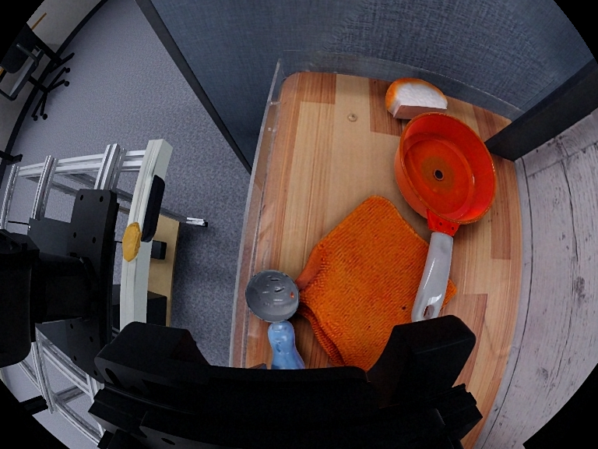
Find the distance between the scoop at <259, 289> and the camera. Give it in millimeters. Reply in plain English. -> Close to 158 mm.
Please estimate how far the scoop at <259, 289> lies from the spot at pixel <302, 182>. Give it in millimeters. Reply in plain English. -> Roughly 85 mm.
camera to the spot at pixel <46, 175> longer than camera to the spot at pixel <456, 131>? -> yep
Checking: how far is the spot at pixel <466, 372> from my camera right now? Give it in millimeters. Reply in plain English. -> Depth: 140 mm.
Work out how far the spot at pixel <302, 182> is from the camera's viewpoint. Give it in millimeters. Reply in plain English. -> The depth is 175 mm.
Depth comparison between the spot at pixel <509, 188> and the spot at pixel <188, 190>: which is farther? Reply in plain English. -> The farther one is the spot at pixel <188, 190>.
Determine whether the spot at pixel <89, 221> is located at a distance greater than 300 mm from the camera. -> nope
